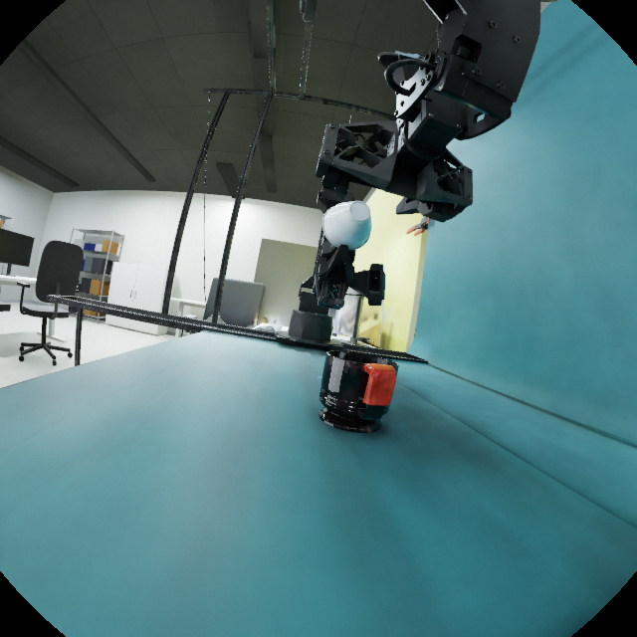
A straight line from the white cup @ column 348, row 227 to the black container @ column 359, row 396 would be 24cm long.
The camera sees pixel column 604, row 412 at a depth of 24cm.
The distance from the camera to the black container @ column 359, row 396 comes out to 24cm.
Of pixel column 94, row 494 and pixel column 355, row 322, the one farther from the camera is pixel column 355, row 322.
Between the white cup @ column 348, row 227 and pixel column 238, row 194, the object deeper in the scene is pixel column 238, row 194.
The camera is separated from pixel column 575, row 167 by 32cm.
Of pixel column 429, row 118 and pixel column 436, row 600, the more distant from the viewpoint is pixel column 429, row 118.
